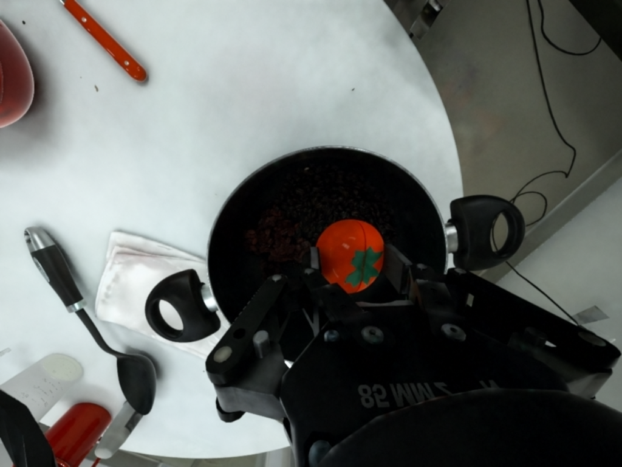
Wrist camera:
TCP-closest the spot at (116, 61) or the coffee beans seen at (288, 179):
coffee beans seen at (288, 179)
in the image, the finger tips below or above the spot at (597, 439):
above
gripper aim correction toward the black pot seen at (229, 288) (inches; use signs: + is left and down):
[+5.0, +2.7]
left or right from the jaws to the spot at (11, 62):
left
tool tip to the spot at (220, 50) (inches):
10.7
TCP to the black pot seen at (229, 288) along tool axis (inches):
2.2
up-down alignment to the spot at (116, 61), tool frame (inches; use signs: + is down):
-7.0
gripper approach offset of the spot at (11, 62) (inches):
3.7
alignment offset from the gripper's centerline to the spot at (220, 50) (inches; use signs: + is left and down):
[+5.3, -7.6]
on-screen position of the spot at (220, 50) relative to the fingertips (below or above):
above
